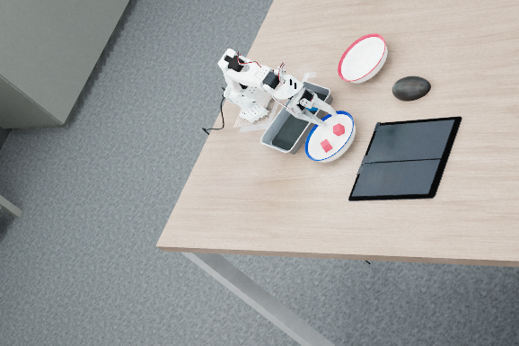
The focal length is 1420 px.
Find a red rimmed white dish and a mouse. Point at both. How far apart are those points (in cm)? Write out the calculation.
Red rimmed white dish: pixel (365, 48), depth ≈ 350.6 cm
Mouse: pixel (412, 92), depth ≈ 327.4 cm
Gap in the image plane ≈ 14.7 cm
Depth gap = 350.6 - 327.4 = 23.2 cm
Straight-line distance = sqrt(gap in the image plane^2 + depth gap^2) = sqrt(14.7^2 + 23.2^2) = 27.5 cm
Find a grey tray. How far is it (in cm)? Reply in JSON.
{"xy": [282, 119], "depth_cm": 356.3}
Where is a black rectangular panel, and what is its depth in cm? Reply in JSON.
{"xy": [398, 156], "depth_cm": 320.3}
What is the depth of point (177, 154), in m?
5.203
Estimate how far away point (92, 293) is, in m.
5.038
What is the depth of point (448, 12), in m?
3.399
